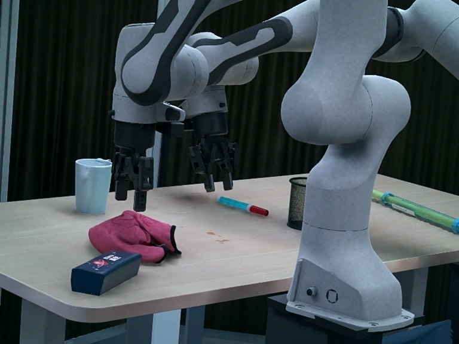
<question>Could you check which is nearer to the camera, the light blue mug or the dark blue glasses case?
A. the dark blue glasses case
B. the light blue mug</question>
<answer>A.</answer>
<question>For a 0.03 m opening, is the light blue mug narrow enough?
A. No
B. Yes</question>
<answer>A.</answer>
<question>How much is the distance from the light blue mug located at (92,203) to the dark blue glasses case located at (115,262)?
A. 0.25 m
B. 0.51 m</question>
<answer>B.</answer>
